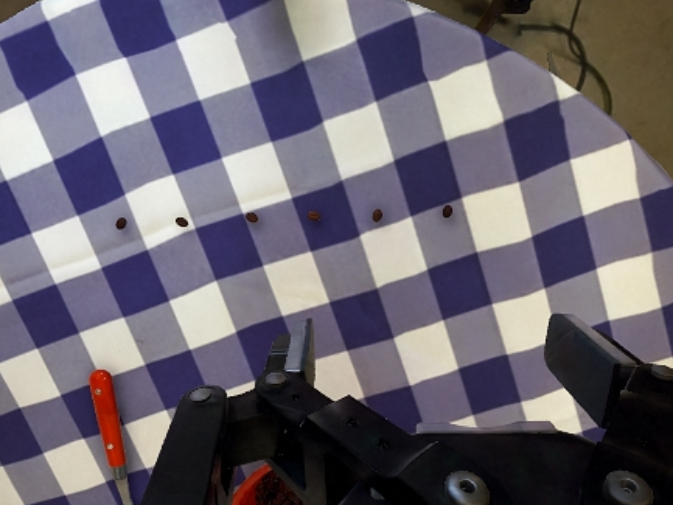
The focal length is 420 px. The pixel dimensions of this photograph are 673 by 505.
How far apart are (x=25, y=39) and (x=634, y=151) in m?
0.45

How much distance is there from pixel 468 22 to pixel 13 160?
0.98m

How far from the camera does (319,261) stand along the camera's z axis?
1.084 ft

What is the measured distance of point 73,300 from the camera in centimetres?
33.6

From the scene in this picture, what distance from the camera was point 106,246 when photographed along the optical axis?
330mm

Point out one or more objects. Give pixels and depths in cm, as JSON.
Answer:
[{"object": "spoon", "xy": [114, 442], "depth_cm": 34.1}]

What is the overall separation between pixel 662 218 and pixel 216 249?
33.7 cm

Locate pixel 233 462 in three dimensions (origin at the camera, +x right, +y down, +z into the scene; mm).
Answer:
(-27, 54, 105)

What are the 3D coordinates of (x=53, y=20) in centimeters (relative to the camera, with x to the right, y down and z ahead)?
(-20.1, -16.2, 30.7)

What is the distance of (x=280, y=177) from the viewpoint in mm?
322

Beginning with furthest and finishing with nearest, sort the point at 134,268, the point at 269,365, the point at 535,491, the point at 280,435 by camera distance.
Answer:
1. the point at 134,268
2. the point at 269,365
3. the point at 280,435
4. the point at 535,491

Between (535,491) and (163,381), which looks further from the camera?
(163,381)

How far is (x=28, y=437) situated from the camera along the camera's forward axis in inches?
13.89

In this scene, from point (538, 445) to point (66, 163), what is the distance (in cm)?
35.7

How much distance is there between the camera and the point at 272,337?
0.34 m

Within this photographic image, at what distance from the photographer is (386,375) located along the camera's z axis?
0.34 m

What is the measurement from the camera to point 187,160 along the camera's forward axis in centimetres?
32.1
